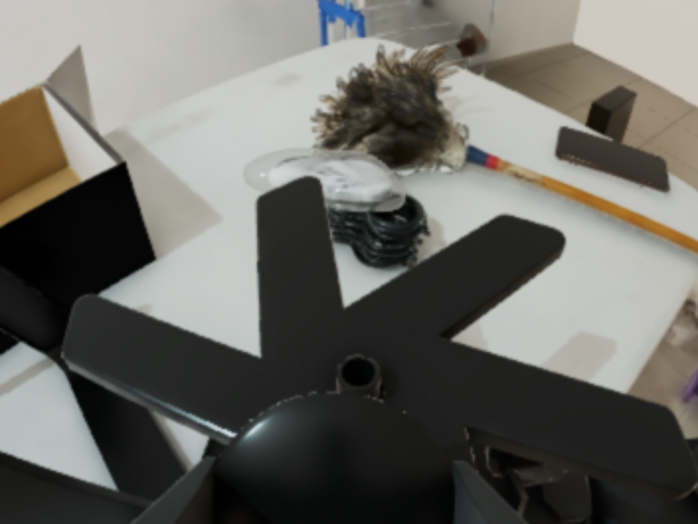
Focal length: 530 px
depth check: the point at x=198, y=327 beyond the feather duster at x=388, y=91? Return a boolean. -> False
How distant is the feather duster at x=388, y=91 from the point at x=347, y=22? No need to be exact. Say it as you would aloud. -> Thirty-nine inches.
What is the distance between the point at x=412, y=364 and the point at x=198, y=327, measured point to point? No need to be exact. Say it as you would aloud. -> Twelve inches.
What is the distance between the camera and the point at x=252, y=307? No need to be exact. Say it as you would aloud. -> Nineteen inches.
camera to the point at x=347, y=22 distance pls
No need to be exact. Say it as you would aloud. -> Fifty-seven inches.
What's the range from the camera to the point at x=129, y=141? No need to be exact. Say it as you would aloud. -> Twenty-seven inches.
